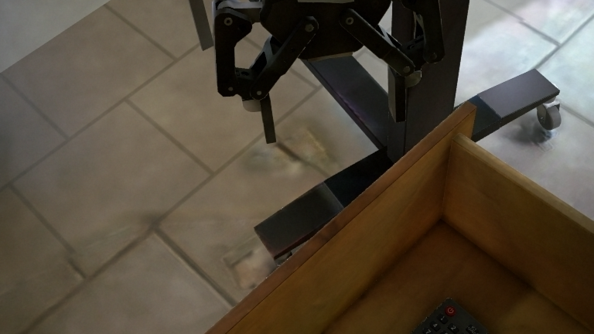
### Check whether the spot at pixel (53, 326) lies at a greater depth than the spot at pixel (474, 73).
no

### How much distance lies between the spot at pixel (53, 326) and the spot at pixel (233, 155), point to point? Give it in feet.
1.6 feet

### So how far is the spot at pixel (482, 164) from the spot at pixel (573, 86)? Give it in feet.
3.5 feet

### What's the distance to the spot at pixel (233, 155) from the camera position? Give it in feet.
4.9 feet

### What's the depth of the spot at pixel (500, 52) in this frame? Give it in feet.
5.3 feet

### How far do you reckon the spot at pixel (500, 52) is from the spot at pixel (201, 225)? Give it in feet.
2.5 feet

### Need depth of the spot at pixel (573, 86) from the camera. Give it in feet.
5.1 feet

